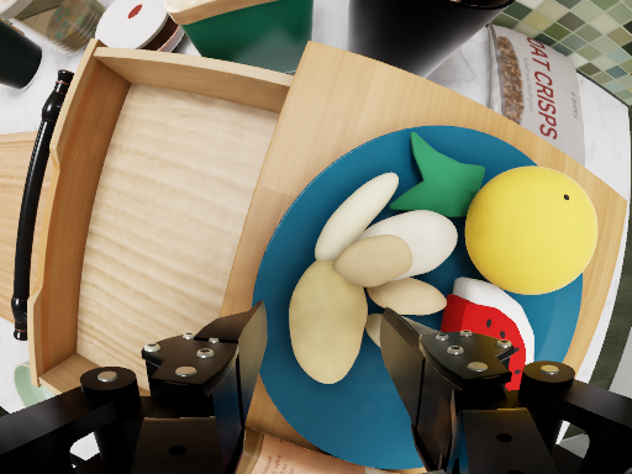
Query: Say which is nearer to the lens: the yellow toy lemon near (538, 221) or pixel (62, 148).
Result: Should be the yellow toy lemon near (538, 221).
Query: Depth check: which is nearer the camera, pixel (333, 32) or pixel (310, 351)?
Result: Should be pixel (310, 351).
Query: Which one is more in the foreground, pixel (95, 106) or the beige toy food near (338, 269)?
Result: Looks like the beige toy food near (338, 269).
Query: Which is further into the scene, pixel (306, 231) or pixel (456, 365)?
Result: Pixel (306, 231) is farther.
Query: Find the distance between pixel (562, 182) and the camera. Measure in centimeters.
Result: Maybe 13.1 cm.
